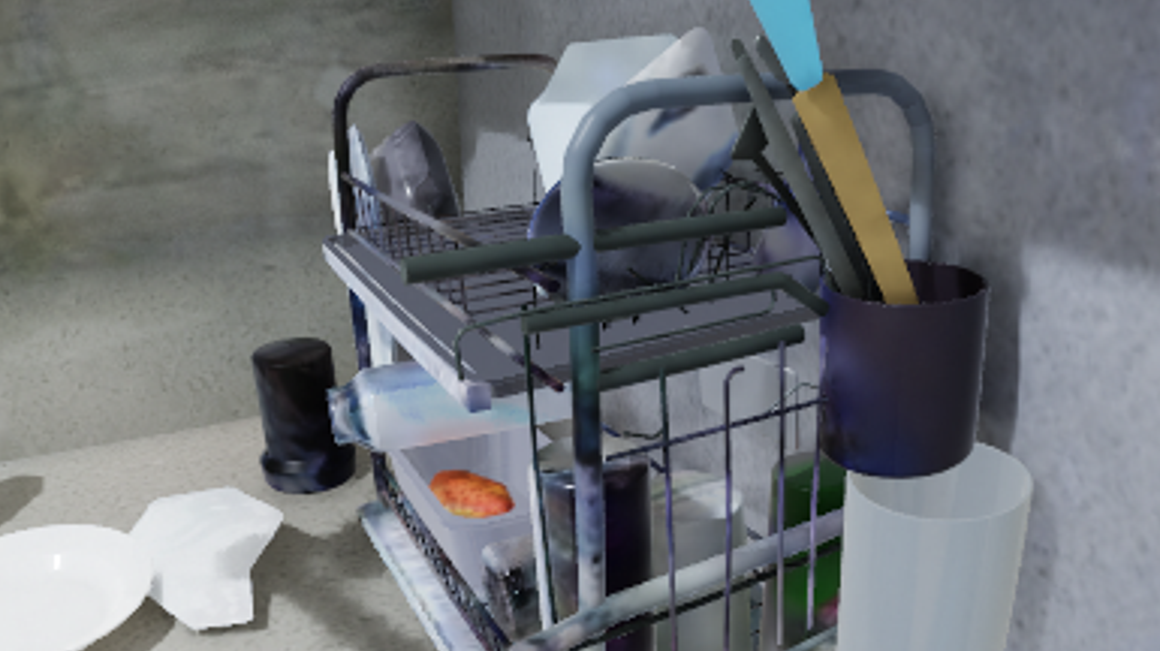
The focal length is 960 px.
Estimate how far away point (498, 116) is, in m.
1.05
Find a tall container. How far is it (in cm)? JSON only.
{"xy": [950, 625], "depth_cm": 41.7}
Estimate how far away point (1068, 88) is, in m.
0.41
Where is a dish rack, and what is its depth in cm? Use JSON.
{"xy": [914, 417], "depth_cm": 42.7}
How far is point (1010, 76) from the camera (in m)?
0.44
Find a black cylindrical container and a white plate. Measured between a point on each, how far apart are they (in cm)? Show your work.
Black cylindrical container: at (299, 432), depth ≈ 89.8 cm
White plate: at (13, 589), depth ≈ 69.0 cm
Difference in the image plane ≈ 25.2 cm
Depth difference = 89.8 − 69.0 = 20.8 cm
Total distance = √(difference in the image plane² + depth difference²) = √(25.2² + 20.8²) = 32.7 cm
